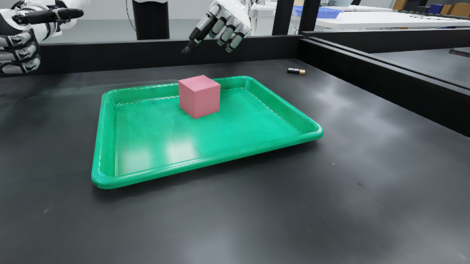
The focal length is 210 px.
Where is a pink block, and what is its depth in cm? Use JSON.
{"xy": [201, 98], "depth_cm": 38.9}
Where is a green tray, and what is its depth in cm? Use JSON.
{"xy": [173, 143], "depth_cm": 34.0}
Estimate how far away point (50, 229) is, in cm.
21.9
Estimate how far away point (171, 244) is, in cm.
21.0
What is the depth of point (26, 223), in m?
0.223
